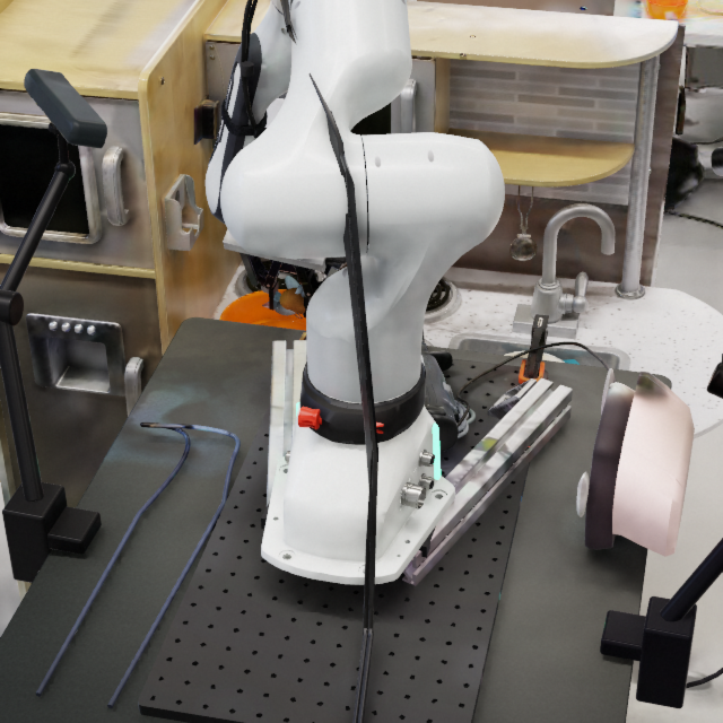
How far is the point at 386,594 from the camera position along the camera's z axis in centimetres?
163.4

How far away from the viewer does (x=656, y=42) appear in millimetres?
2187

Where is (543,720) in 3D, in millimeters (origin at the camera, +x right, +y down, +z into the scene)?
(166, 325, 1514)

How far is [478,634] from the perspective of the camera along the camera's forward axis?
1.588 m

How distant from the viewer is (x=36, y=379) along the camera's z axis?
2.333 meters

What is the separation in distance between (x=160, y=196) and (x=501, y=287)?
59.1cm

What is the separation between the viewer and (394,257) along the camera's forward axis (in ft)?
4.915

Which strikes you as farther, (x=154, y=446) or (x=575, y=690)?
(x=154, y=446)

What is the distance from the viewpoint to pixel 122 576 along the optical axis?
1.677m

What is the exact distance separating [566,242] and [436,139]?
1014mm

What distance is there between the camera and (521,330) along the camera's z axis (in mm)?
2381

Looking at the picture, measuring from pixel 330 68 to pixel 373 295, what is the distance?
209mm

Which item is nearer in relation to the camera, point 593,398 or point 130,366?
point 593,398

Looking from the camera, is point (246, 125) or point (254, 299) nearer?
point (246, 125)

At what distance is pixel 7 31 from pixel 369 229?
917mm

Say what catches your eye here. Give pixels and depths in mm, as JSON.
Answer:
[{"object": "hanging utensil", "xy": [520, 244], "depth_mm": 2428}, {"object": "tap spout", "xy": [558, 221], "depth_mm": 2296}, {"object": "pale pink rounded block", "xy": [636, 436], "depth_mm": 1599}, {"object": "tap lever", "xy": [572, 301], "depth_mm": 2359}]

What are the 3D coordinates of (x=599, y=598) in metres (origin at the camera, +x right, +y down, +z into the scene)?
(0.234, 0.233, 1.645)

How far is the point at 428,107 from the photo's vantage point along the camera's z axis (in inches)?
87.38
